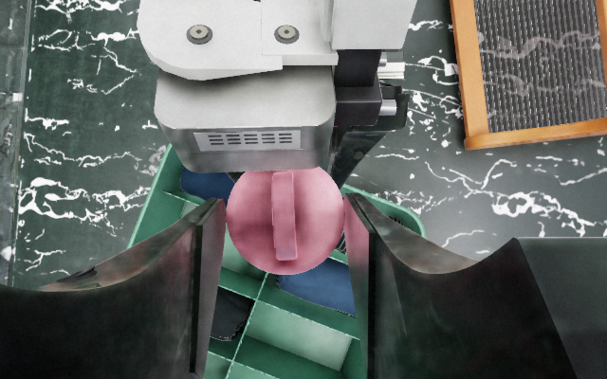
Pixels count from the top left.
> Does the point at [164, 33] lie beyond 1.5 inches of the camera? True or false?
true
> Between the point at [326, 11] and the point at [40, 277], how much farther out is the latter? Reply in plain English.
The extra depth of the point at [40, 277] over the point at [326, 11] is 13.3 inches.
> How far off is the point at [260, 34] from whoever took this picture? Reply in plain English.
The range from the camera to the point at [260, 34] is 3.7 inches.
